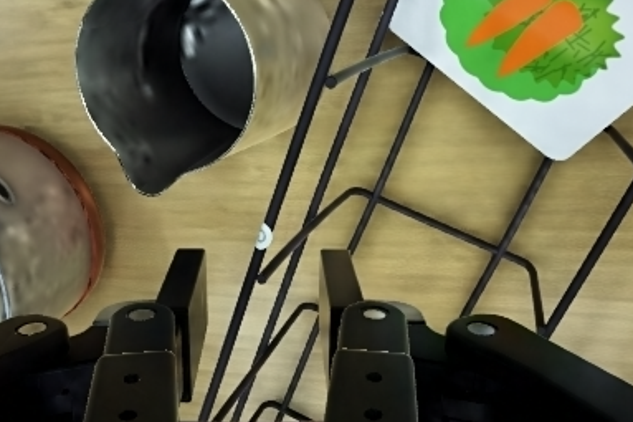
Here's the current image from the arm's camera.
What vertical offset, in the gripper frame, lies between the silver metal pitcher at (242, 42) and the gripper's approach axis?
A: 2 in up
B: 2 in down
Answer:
A
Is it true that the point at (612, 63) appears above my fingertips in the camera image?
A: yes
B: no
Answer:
A
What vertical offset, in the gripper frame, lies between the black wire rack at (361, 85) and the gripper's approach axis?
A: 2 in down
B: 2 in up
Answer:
B
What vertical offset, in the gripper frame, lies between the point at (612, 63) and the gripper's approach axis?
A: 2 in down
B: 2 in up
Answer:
B
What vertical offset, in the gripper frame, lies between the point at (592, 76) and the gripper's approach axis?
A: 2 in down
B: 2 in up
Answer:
B
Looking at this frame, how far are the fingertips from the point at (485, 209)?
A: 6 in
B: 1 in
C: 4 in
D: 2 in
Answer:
A
